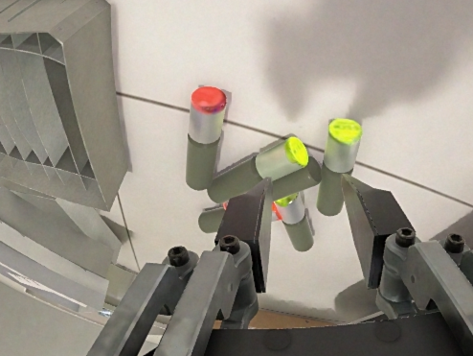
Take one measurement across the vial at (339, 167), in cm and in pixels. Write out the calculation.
True size ≈ 2.0 cm
Endpoints: (321, 165), (353, 170)
Apparent size = √((353 - 321)² + (170 - 165)²) = 32 px
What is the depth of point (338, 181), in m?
0.185
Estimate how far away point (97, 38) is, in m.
0.121
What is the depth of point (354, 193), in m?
0.105
